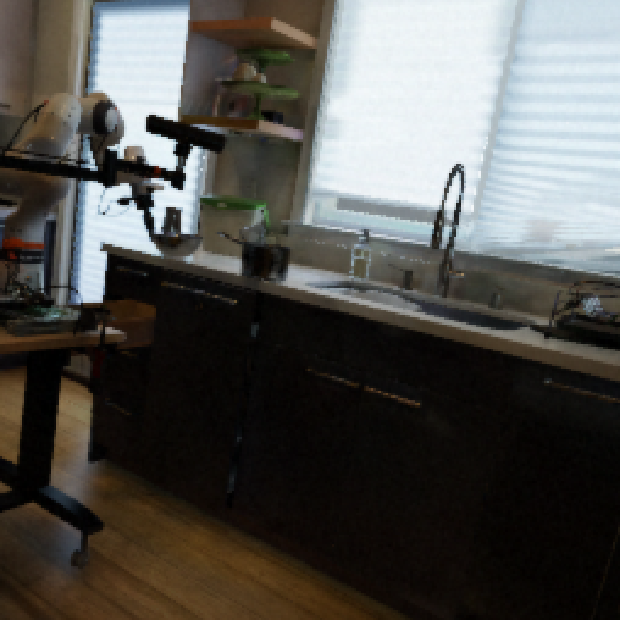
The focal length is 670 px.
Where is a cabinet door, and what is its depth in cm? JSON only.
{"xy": [423, 472], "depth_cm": 187.8}
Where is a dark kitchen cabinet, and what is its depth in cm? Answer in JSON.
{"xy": [303, 457], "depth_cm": 212.4}
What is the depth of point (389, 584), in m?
1.979
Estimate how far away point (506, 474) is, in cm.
174.1
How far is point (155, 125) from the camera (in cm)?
141.3
